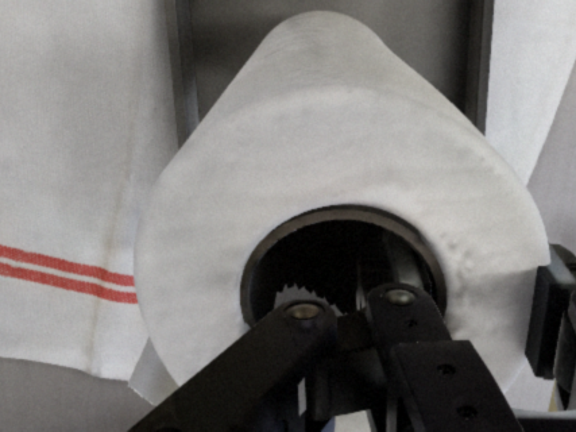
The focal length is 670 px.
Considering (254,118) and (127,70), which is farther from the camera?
(127,70)

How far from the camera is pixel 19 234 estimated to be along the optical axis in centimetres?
50.1

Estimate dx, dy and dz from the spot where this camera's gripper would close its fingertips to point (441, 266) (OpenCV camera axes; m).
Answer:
(-0.009, -0.001, -0.028)

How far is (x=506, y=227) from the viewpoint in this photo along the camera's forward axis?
0.136 metres

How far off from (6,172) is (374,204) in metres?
0.411

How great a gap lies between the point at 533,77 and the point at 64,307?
1.270 ft

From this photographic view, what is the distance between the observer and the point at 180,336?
0.487 feet

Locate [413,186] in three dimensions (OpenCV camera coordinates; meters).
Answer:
(0.025, -0.006, 0.134)

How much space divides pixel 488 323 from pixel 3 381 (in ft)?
1.649

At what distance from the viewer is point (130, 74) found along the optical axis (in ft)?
1.497

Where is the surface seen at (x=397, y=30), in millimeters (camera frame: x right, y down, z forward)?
(72, -123, 439)

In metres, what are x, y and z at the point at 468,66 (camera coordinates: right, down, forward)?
(0.121, -0.100, 0.444)

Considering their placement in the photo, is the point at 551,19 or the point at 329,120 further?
the point at 551,19

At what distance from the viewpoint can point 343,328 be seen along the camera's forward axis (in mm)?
125

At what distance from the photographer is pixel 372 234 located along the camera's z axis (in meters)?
0.224

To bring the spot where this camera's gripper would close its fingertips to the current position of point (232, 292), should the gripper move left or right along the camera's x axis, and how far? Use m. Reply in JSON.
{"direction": "left", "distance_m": 0.054}

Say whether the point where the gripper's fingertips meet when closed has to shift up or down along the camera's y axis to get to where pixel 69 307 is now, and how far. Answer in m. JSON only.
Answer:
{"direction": "down", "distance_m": 0.059}

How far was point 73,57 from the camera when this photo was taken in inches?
17.85

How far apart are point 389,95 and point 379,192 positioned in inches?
0.77

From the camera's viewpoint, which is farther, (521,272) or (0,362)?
(0,362)

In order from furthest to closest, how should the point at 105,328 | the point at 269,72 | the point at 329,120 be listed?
the point at 105,328
the point at 269,72
the point at 329,120

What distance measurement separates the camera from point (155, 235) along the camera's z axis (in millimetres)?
140

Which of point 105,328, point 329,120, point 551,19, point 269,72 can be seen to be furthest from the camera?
point 105,328

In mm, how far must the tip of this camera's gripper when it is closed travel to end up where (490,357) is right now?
30

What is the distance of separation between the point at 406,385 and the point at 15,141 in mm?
442

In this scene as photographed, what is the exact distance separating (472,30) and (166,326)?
34.9 centimetres

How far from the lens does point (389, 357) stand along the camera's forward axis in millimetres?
105
